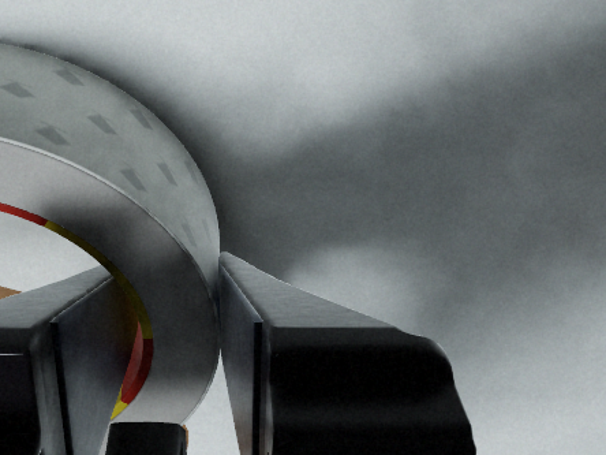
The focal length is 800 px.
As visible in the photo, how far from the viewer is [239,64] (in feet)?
0.570

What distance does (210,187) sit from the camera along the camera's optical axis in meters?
0.194

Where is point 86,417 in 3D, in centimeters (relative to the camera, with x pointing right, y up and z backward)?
(-4.1, -3.6, -15.0)

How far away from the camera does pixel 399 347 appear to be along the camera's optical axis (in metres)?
0.125

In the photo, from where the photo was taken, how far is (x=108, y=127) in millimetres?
160

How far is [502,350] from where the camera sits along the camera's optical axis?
24.2 cm

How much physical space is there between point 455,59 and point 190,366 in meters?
0.091

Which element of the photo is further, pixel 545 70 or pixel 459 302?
pixel 459 302

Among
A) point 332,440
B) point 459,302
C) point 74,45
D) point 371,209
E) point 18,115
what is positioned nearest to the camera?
point 332,440

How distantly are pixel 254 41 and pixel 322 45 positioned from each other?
15 mm

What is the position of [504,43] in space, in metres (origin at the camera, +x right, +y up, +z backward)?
(0.043, 0.040, -0.177)

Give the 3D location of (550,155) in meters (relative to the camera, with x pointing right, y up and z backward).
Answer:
(0.059, 0.017, -0.197)

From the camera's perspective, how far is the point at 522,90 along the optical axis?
0.185 meters

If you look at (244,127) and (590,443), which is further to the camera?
(590,443)

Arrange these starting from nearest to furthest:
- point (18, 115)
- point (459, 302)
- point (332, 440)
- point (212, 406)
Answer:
1. point (332, 440)
2. point (18, 115)
3. point (459, 302)
4. point (212, 406)

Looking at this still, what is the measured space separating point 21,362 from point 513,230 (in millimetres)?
136

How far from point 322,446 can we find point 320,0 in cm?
9.3

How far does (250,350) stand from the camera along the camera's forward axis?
13.9 cm

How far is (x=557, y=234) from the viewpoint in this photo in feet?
0.703

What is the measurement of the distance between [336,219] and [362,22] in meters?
0.054

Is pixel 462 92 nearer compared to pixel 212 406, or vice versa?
pixel 462 92

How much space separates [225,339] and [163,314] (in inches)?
0.58

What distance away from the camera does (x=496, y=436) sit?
10.62 inches
